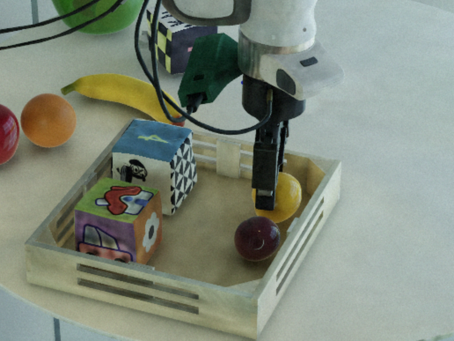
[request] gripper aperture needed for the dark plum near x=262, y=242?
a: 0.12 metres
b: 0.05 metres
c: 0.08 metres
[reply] b
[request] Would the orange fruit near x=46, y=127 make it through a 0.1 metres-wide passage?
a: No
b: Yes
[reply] b
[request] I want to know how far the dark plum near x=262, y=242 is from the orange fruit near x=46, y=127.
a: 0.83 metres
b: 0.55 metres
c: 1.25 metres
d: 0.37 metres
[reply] d
